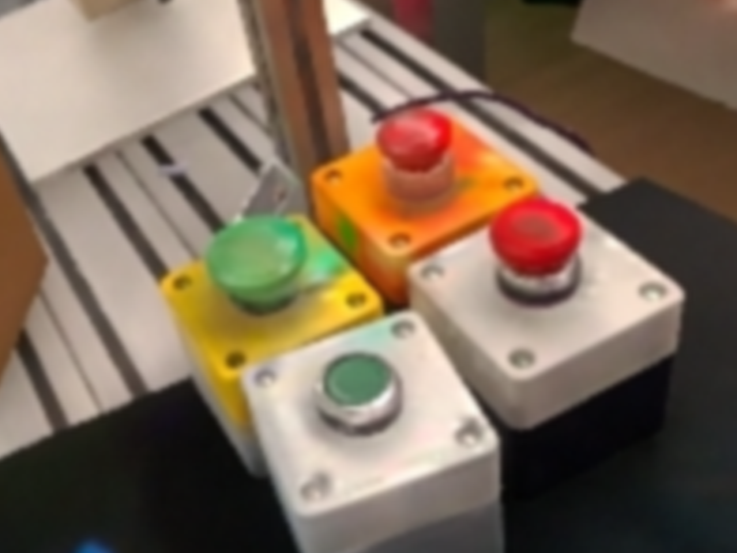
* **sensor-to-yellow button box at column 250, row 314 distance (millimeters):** 398
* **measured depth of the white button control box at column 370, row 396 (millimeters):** 339
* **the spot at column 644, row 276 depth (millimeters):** 381
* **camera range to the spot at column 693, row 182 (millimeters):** 1659
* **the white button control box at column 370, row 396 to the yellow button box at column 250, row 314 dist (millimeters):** 79
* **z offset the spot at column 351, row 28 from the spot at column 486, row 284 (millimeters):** 273
